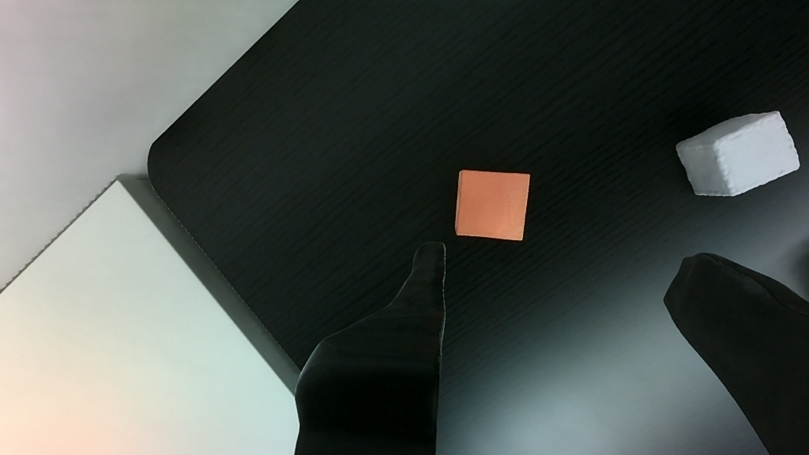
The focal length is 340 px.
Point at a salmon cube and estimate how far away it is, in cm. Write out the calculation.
Location: (504, 200)
Opposite edges: (456, 202), (526, 207)
Size in the image = sqrt((526 - 456)^2 + (207 - 202)^2) = 70 px
Actual size: about 3.6 cm
Distance from the camera = focal length * actual size / size in the image = 340 * 3.6 / 70 = 17.5 cm
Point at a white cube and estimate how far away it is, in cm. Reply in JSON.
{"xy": [728, 171], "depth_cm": 16.9}
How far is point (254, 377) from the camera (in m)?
0.233
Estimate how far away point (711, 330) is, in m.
0.099
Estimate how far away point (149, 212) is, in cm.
23.1
